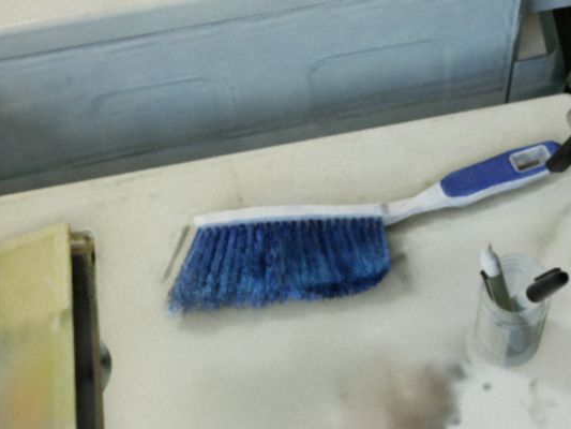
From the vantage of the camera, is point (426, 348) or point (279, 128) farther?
point (279, 128)

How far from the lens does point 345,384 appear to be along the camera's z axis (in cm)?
67.2

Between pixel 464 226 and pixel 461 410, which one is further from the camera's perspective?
pixel 464 226

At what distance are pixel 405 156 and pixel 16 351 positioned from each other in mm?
333

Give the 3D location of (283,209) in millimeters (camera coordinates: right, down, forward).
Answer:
(-2, -4, 700)

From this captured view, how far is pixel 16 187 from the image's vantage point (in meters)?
0.96

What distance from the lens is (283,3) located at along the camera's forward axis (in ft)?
2.50

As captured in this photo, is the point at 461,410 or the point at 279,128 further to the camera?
the point at 279,128

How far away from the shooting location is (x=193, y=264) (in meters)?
0.69

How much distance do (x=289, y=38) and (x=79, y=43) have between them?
0.17 metres

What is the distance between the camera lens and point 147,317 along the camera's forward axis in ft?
2.34

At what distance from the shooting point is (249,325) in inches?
27.56

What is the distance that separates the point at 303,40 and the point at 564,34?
1279 mm

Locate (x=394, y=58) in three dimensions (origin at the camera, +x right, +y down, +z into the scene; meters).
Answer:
(0.098, -0.140, 0.845)

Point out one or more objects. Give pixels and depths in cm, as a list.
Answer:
- pen (490, 275): 56.5 cm
- clear container (507, 335): 60.2 cm
- marker (553, 276): 54.4 cm
- blue brush (227, 228): 71.2 cm
- yellowish rectangular slab (10, 319): 70.7 cm

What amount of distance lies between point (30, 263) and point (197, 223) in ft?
0.44

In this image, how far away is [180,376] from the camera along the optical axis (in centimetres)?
68.9

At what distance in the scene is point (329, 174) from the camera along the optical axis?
748mm
